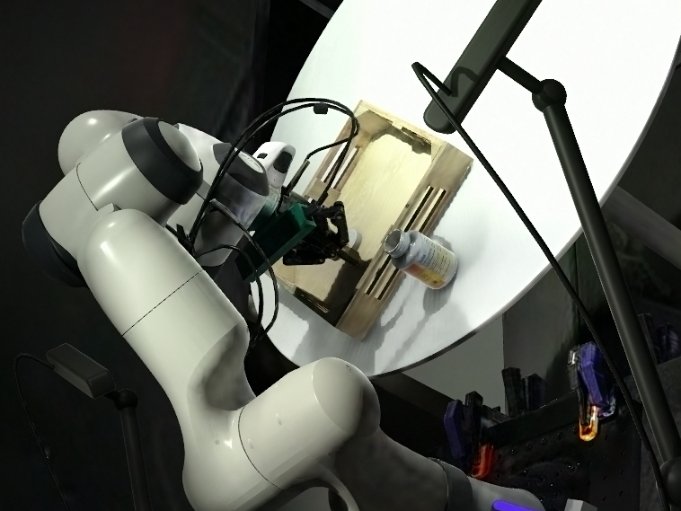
farther from camera: the spot at pixel <286, 367> or the bottle seen at <427, 258>?
Answer:
the spot at pixel <286, 367>
I'd like the distance from the camera to the spot at pixel <321, 351>.
Answer:
2.53 meters
How far is the bottle seen at <427, 258> to the spot at pixel <490, 462>?
Answer:
0.31 meters
Distance of the spot at pixel <444, 412> from camera < 7.4 meters? Return a boolean.
Answer:
true
